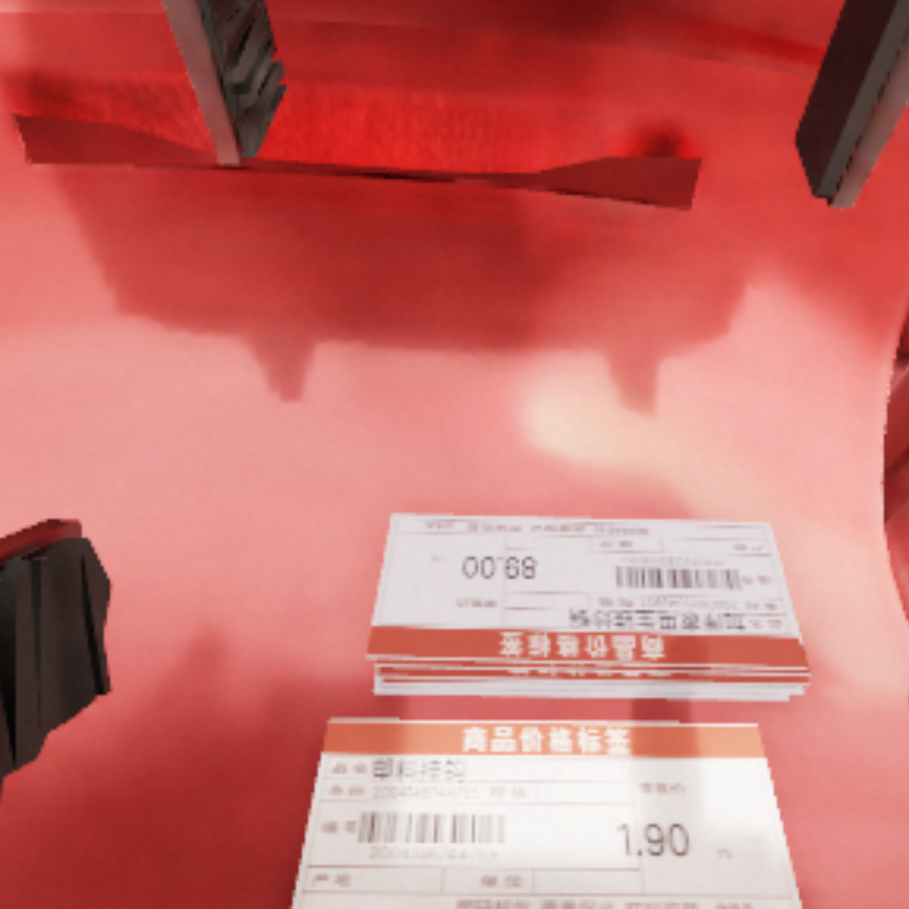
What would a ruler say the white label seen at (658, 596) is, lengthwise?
~3.7 inches
